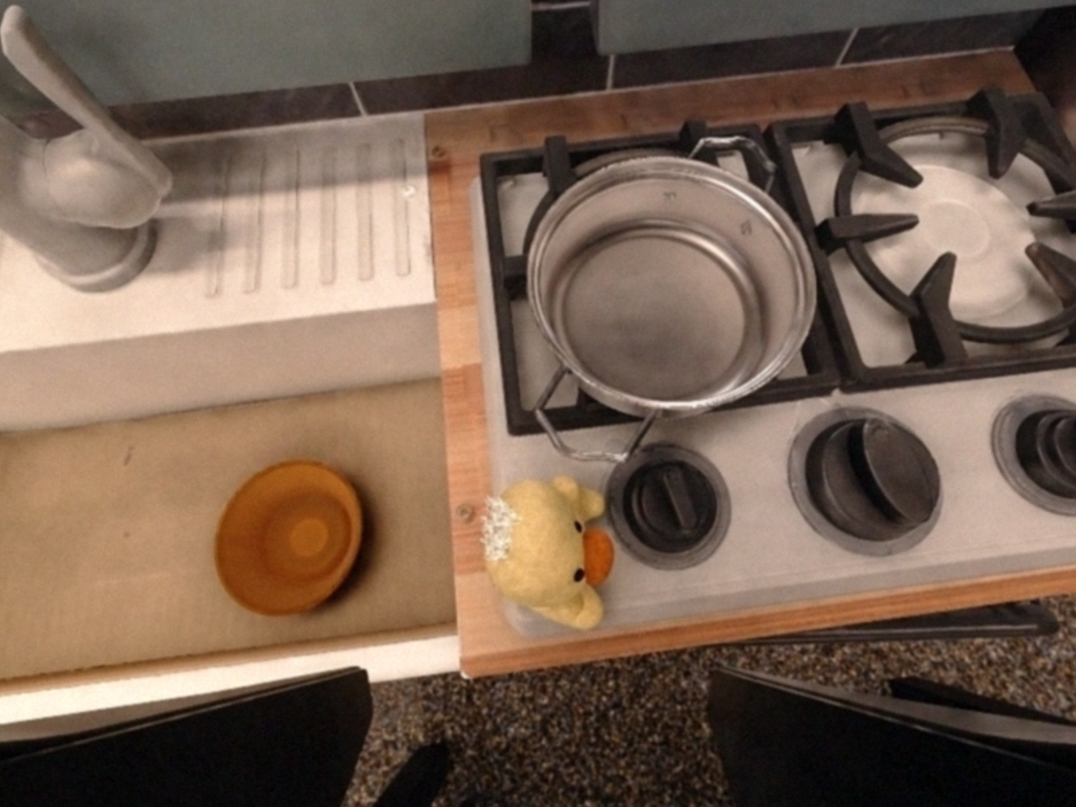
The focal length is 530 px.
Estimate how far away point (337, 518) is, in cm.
30.8
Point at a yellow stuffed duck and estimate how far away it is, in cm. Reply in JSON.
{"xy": [546, 573], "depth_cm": 14.1}
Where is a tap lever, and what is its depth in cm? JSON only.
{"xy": [125, 178], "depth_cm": 21.2}
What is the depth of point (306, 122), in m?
0.281
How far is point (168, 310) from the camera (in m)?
0.250
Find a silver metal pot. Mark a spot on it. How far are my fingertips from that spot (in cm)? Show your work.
Where the fingertips would meet: at (540, 688), depth ≈ 9.8 cm
Silver metal pot: at (662, 286), depth ≈ 21.3 cm
Ahead = object depth - fingertip depth = 21.3 - 9.8 = 11.5 cm
Right of the fingertips ≈ 4.7 cm
Down from the fingertips ≈ -9.9 cm
Total distance = sqrt(ahead^2 + right^2 + down^2) = sqrt(11.5^2 + 4.7^2 + (-9.9)^2) = 15.9 cm
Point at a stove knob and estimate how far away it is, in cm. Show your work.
Location: (1052, 436)
Edge pixels: (1072, 410), (1072, 498)
Span in pixels = 498 - 410 = 88 px
Real span ≈ 3.4 cm
Distance = focal length * real span / span in pixels = 530 * 3.4 / 88 = 20.5 cm
